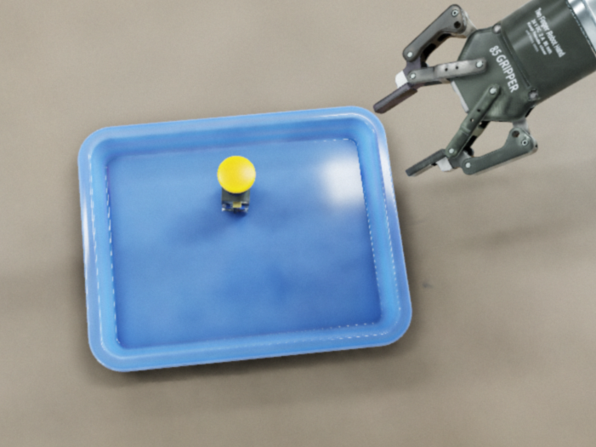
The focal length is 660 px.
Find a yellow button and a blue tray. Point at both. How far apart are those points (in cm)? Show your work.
Yellow button: pixel (233, 182), depth ≈ 65.1 cm
Blue tray: pixel (284, 296), depth ≈ 71.1 cm
Gap across the image ≈ 12.4 cm
Depth gap = 71.1 - 65.1 = 6.0 cm
Total distance = √(gap across the image² + depth gap²) = √(12.4² + 6.0²) = 13.8 cm
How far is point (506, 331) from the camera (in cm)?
71.2
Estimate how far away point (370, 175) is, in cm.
72.6
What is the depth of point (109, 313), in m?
0.692
